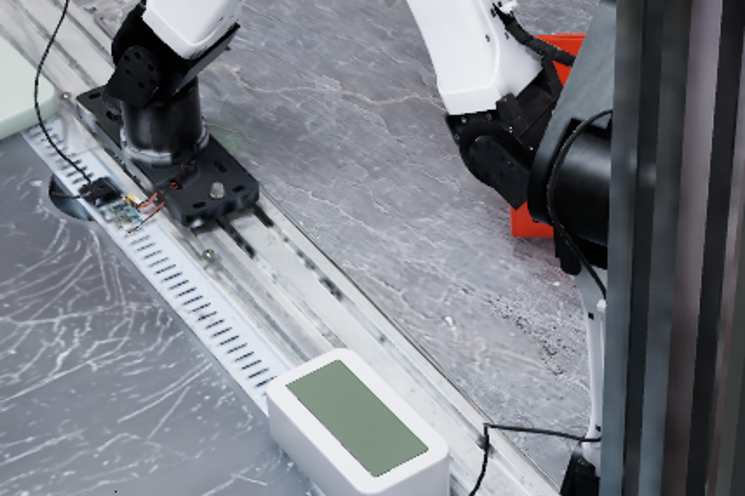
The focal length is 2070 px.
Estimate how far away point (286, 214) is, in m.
1.66
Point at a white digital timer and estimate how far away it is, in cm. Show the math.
Pixel: (343, 409)
Opposite edges: (313, 483), (403, 399)
Apparent span = sqrt((403 - 313)^2 + (483 - 399)^2) = 123 px
True span: about 8.5 cm
Distance = focal length * true span / apparent span = 2070 * 8.5 / 123 = 143.0 cm
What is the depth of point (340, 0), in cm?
188.4
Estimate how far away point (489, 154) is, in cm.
144.1
